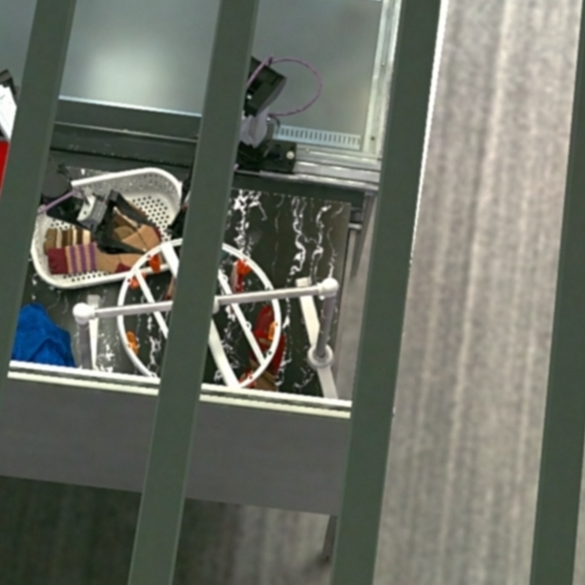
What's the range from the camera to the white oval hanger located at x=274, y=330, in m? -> 3.47
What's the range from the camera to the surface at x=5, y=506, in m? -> 4.48
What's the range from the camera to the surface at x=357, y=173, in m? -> 3.97
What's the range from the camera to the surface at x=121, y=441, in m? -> 3.29
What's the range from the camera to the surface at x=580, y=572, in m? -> 4.49
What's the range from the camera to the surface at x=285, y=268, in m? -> 3.90
